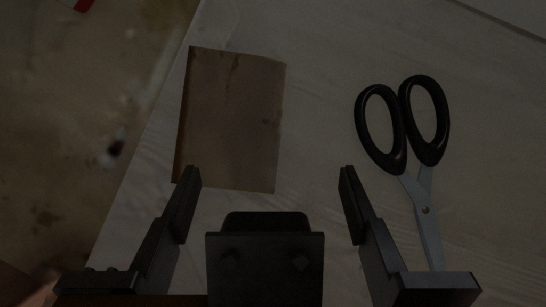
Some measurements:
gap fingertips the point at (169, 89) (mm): 110
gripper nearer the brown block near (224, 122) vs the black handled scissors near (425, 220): brown block
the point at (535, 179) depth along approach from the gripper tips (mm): 56
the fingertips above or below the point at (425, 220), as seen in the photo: above
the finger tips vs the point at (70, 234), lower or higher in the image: higher
